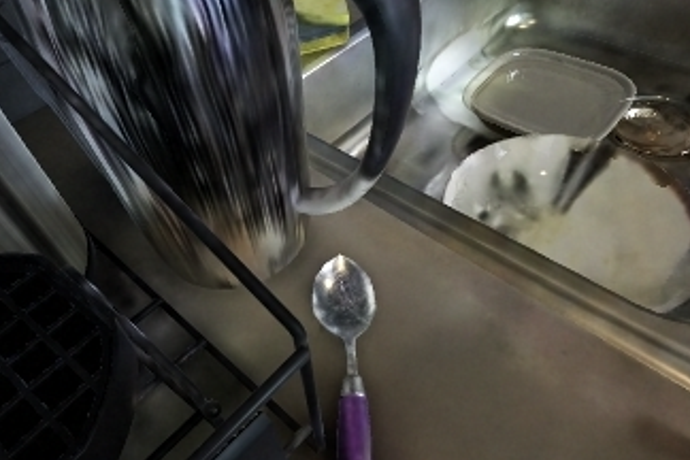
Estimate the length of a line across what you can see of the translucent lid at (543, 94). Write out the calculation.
Physical size ≈ 16.1 cm
Opposite edges: (475, 75), (621, 117)
Size in pixels = √((621 − 475)² + (117 − 75)²) = 152 px
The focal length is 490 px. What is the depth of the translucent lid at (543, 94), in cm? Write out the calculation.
Distance = focal length × physical size ÷ size in pixels = 490 × 16.1 ÷ 152 = 51.9 cm
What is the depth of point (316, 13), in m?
0.448
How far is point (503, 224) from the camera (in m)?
0.469
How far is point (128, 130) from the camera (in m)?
0.194
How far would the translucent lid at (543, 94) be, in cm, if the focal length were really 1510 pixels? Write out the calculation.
Distance = focal length × physical size ÷ size in pixels = 1510 × 16.1 ÷ 152 = 159.9 cm
